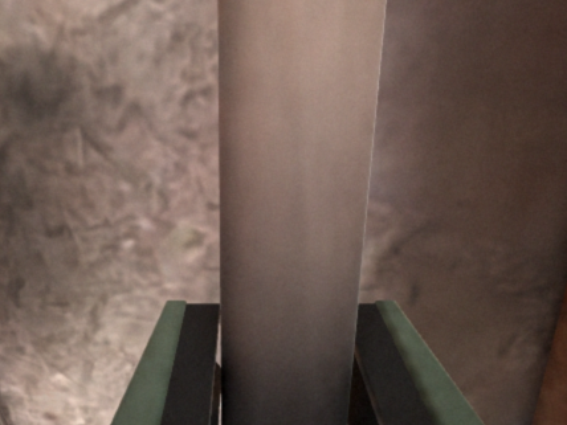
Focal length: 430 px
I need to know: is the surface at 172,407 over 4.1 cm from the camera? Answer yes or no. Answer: yes
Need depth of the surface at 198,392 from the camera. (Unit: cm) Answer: roughly 7.2 cm
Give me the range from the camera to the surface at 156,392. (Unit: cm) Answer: roughly 7.1 cm
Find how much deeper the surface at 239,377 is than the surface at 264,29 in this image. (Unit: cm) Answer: roughly 2.4 cm
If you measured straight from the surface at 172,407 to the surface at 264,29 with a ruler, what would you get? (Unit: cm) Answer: roughly 5.9 cm
